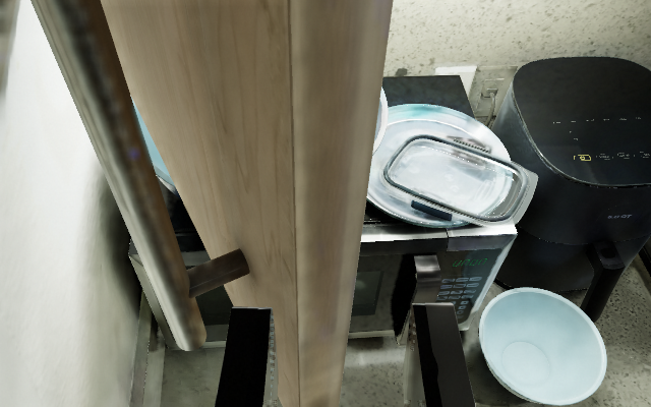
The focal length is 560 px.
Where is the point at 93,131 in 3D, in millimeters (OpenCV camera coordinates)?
(-53, -16, 128)

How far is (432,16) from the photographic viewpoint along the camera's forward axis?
0.86 m

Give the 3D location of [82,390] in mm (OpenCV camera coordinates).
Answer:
(-245, 188, 570)

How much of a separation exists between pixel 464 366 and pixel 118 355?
2.266ft

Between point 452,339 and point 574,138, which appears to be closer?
point 452,339

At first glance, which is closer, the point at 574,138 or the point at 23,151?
the point at 23,151

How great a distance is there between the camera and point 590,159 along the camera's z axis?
77.9 cm

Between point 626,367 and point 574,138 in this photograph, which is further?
point 626,367

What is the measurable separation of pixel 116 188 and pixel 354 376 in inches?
30.80

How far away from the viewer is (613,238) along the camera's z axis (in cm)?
85.5

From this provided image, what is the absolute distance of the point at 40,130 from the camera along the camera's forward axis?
499mm

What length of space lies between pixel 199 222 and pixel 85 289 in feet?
1.21

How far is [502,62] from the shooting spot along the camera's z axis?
0.94m

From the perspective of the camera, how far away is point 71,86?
11.8 centimetres

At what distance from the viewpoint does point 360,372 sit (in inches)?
34.46

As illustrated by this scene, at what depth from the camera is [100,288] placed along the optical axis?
64.2cm

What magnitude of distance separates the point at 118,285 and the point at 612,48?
0.86 meters

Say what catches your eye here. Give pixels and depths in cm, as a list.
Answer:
- small light blue bowl (523, 341): 91.4 cm
- clear lid (432, 182): 74.0 cm
